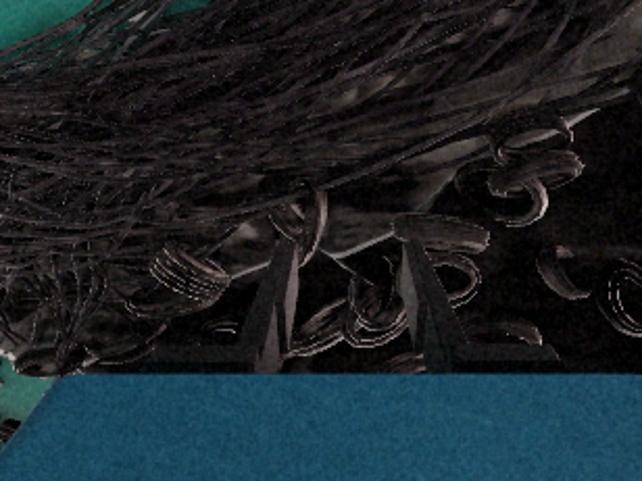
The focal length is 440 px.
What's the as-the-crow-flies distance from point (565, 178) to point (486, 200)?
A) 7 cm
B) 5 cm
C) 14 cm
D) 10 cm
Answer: B)
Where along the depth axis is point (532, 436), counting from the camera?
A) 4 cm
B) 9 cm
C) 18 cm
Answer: B)
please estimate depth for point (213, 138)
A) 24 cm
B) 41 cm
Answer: A)
